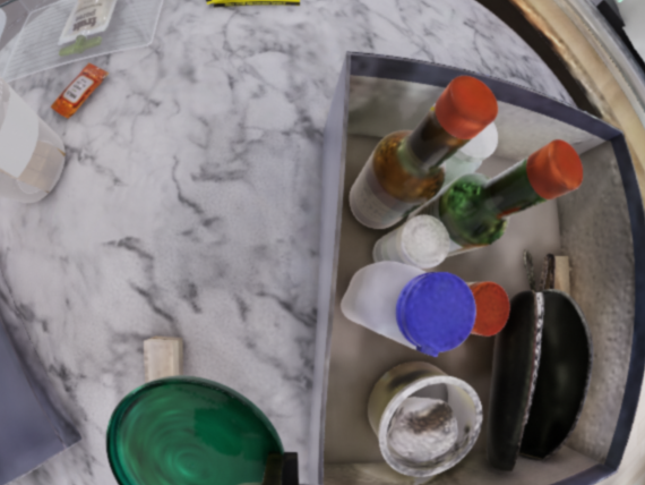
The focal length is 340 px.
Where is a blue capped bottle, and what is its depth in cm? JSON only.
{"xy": [367, 299], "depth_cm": 18.5}
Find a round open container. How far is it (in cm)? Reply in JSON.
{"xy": [431, 416], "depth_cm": 22.8}
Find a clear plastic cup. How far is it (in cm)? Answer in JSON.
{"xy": [5, 166], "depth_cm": 21.0}
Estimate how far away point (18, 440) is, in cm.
23.5
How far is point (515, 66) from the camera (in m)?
0.324
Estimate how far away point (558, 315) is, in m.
0.254
